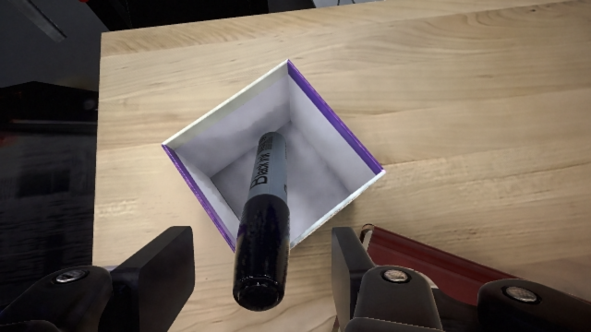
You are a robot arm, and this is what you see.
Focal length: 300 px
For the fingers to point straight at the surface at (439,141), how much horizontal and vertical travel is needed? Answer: right 124 millimetres and up 38 millimetres
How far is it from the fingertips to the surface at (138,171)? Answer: 171 millimetres
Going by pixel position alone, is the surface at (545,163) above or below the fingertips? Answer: above
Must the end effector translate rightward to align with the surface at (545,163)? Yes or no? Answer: yes
